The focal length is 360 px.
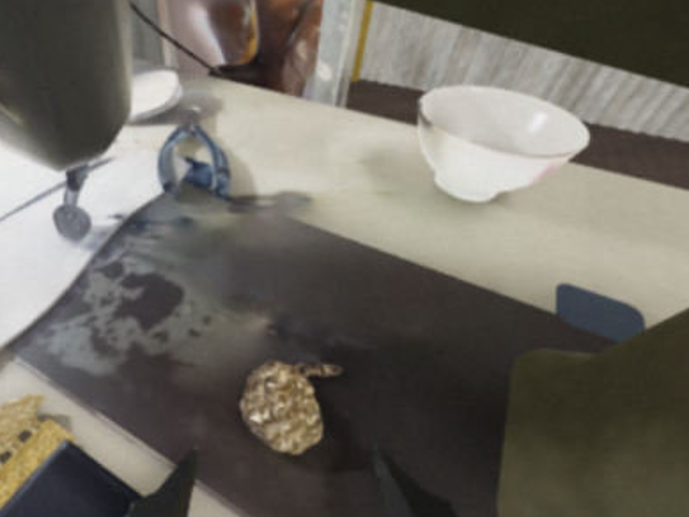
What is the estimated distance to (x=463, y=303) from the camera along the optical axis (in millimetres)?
243

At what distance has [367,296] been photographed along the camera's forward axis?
0.759 feet

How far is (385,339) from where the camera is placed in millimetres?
211

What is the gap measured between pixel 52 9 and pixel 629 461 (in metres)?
0.250

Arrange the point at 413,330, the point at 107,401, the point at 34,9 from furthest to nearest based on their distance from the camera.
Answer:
the point at 413,330 → the point at 107,401 → the point at 34,9

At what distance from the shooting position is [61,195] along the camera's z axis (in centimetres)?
24.1

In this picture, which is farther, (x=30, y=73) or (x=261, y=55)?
(x=261, y=55)

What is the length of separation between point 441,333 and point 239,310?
11.6 cm

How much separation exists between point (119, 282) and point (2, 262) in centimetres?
7.9

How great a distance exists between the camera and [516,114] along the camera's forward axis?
13.76 inches

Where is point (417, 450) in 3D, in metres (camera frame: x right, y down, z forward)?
(0.029, 0.087, 0.171)

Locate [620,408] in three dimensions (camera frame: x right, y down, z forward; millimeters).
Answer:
(95, 55, 155)

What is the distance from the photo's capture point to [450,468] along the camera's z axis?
0.170 meters

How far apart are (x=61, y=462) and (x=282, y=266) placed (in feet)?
0.509

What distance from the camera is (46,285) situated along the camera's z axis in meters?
0.183

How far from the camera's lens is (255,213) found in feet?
0.884
